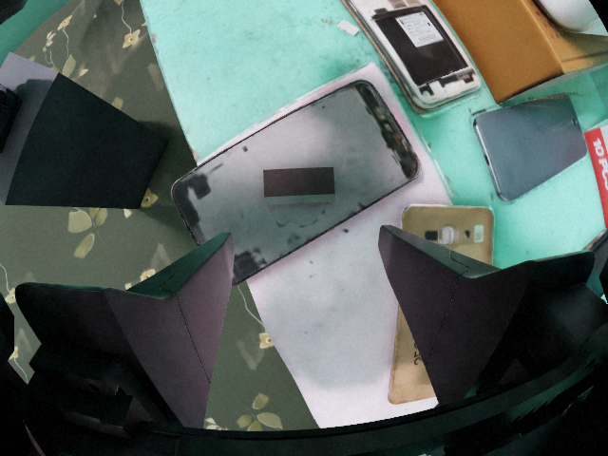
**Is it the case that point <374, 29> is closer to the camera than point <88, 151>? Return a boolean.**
true

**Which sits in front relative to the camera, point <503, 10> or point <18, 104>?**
point <503, 10>

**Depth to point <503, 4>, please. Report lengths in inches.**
5 inches

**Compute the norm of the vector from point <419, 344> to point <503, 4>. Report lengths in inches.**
9 inches

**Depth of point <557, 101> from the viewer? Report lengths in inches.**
7 inches

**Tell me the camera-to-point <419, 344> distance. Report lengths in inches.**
3 inches

